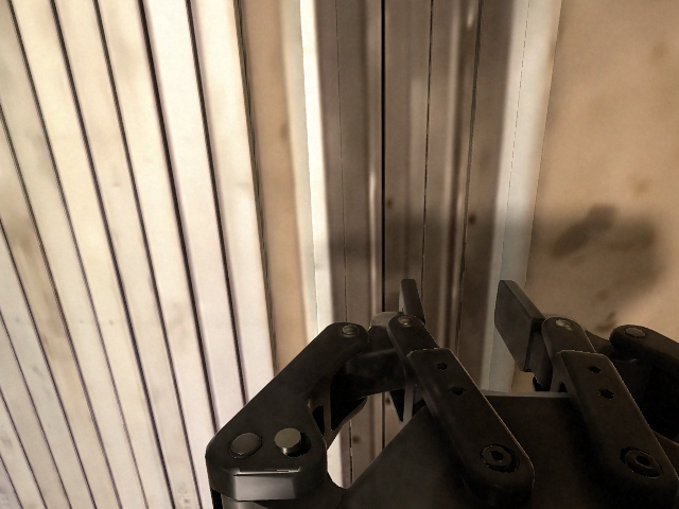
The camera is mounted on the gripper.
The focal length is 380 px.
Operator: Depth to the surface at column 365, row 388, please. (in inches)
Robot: 4.7
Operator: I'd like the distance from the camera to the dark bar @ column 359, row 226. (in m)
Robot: 0.220
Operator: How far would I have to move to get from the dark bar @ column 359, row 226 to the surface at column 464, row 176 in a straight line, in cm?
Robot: 6.4
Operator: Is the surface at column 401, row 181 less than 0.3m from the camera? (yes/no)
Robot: Yes
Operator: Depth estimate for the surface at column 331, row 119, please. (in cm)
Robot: 20.5
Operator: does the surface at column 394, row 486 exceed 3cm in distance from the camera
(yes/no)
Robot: Yes
